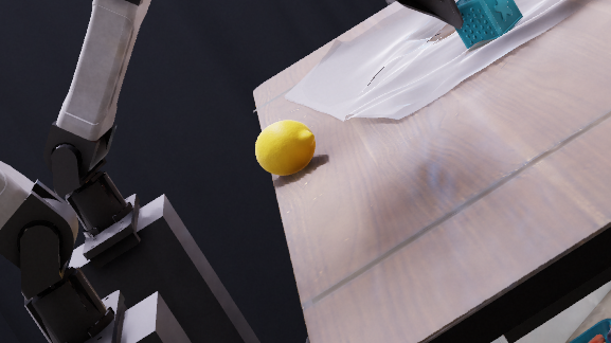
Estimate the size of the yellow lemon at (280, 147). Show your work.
Physical span ≈ 6.6 cm
Endpoints: (255, 147), (315, 147)
Span in the image = 315 - 255 = 60 px
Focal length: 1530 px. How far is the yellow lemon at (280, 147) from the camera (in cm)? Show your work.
Distance = focal length × physical span / span in the image = 1530 × 6.6 / 60 = 168.3 cm
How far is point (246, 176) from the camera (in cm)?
362.3
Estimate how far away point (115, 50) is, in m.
1.86
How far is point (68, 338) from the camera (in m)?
1.44
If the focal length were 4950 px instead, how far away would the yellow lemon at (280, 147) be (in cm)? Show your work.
Distance = focal length × physical span / span in the image = 4950 × 6.6 / 60 = 544.5 cm
